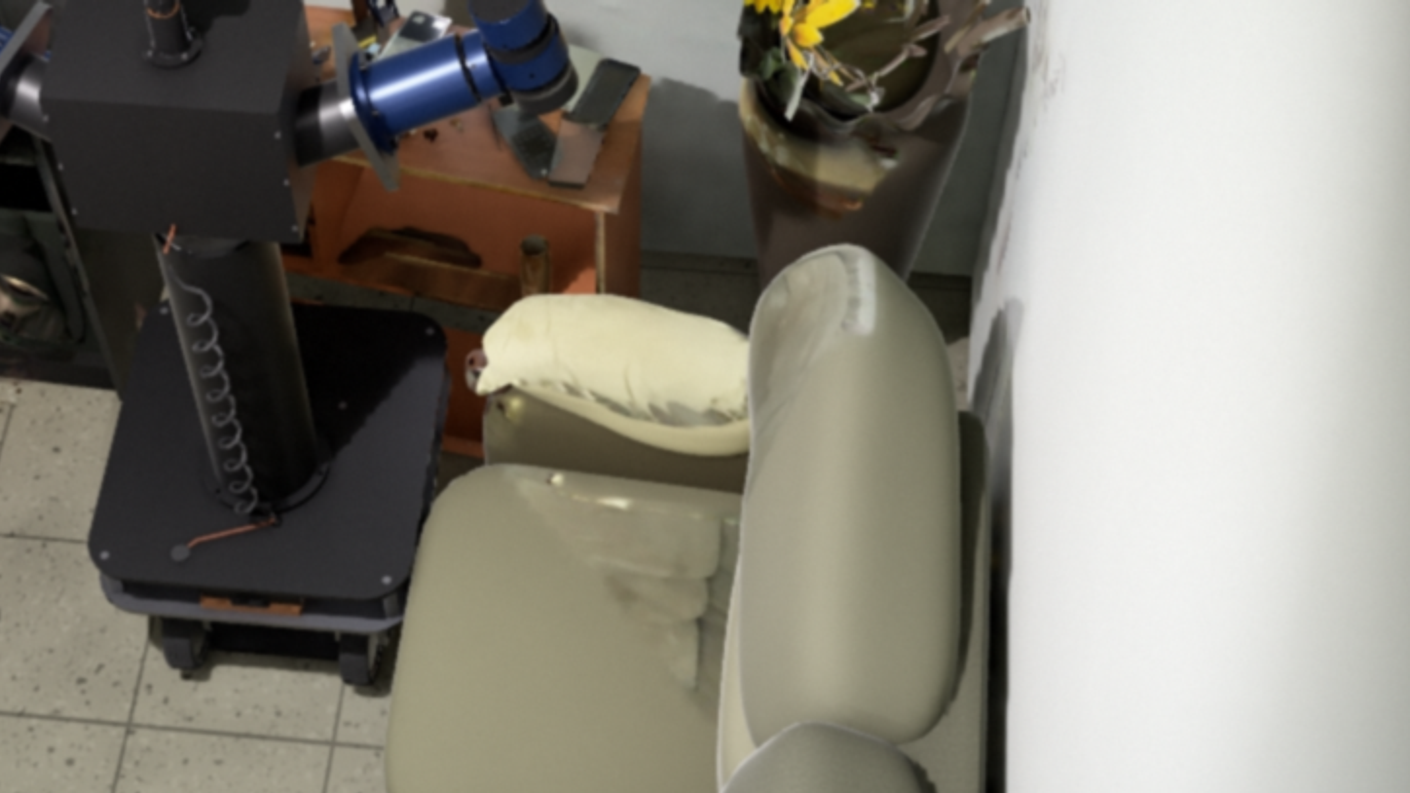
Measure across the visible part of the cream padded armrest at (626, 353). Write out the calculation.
True span ≈ 19.1 cm
Edges: (608, 428), (640, 300)
Span in pixels = √((640 - 608)² + (428 - 300)²) = 132 px
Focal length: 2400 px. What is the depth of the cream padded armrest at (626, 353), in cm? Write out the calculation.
Distance = focal length × true span / span in pixels = 2400 × 19.1 / 132 = 347.3 cm
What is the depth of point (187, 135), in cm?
285.0
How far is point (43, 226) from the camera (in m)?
3.820
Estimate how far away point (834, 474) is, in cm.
303.5
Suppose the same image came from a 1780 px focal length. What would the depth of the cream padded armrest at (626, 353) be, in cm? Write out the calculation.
Distance = focal length × true span / span in pixels = 1780 × 19.1 / 132 = 257.6 cm
